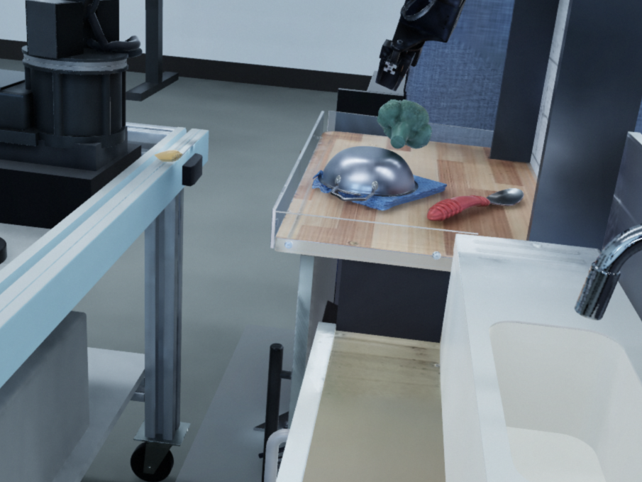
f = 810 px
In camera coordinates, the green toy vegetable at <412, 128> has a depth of 0.786 m.
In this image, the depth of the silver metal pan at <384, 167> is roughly 0.752 m.
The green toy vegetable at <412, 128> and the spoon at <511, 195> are 0.120 m apart.
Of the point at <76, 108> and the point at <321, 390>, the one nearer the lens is the point at <321, 390>.
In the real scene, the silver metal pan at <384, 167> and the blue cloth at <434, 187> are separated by 0.066 m, point to point.
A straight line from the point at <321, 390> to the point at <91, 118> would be 0.350 m long.
